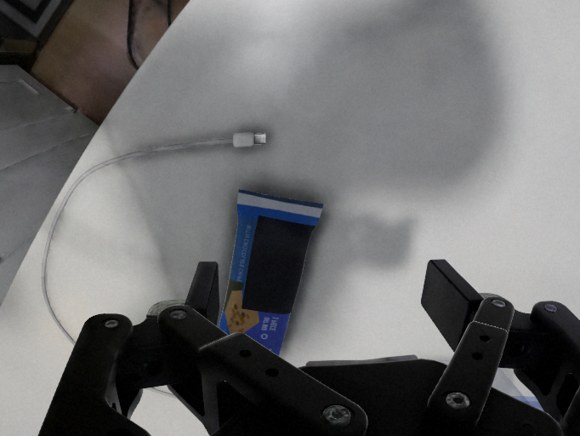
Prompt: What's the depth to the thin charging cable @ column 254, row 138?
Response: 23.0 centimetres

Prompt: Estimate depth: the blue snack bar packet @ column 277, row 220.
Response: 24.0 centimetres

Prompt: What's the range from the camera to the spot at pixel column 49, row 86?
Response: 102.7 centimetres

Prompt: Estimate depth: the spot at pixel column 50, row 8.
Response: 94.3 centimetres

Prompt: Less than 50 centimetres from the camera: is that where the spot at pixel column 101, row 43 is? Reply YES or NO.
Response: NO

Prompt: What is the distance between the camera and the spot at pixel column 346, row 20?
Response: 21.5 centimetres

